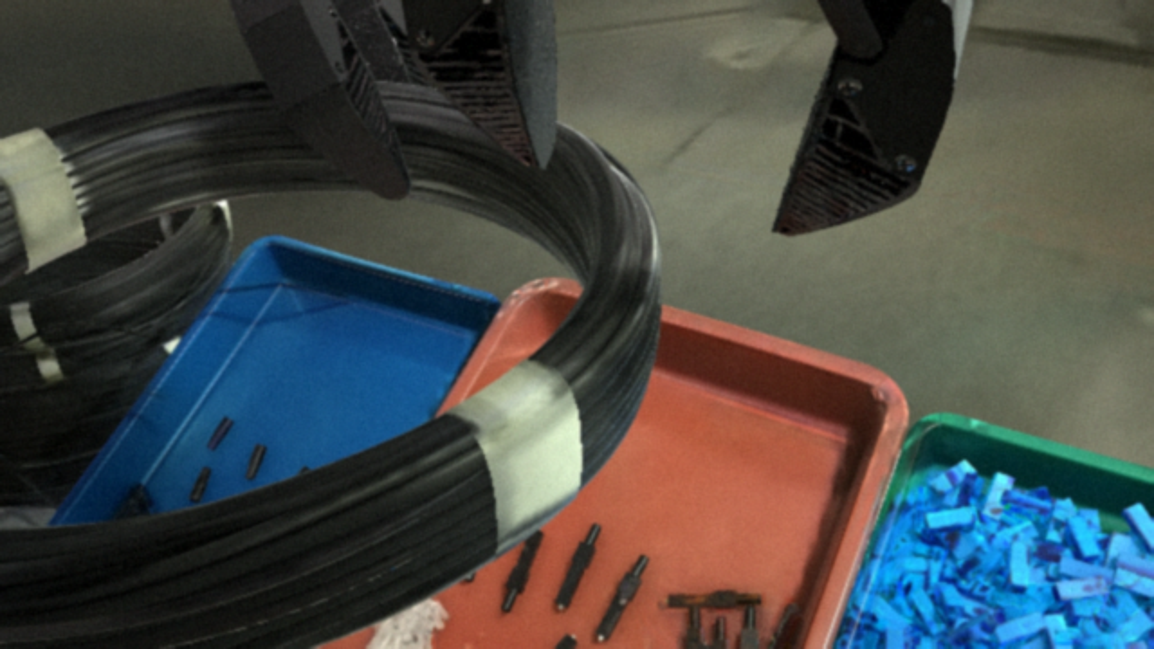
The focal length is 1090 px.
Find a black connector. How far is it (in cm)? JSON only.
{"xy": [586, 548], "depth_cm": 65.8}
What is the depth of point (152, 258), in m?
0.782
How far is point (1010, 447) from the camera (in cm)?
62.9
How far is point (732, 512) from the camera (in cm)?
66.6
